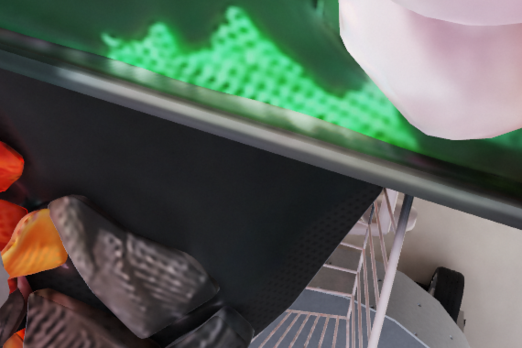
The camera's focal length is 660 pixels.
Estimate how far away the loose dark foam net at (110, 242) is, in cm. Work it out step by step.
Physical size ≈ 13.1 cm
Edge pixels: (64, 196), (183, 315)
Apparent size = √((183 − 64)² + (315 − 196)²) = 168 px
Depth = focal length × physical size ÷ apparent size = 660 × 13.1 ÷ 168 = 51.5 cm
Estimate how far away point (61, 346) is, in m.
0.523
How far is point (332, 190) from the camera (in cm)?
54.4
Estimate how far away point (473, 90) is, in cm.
17.8
